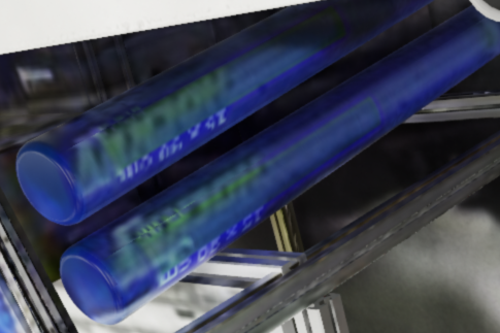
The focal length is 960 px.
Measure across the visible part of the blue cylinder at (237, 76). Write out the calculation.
True size: about 8.9 cm
Endpoints: (219, 42), (256, 111)
Apparent size = sqrt((256 - 219)^2 + (111 - 42)^2) = 78 px
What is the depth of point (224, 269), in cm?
106.5
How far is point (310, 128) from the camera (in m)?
1.170
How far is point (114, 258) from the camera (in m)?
0.937
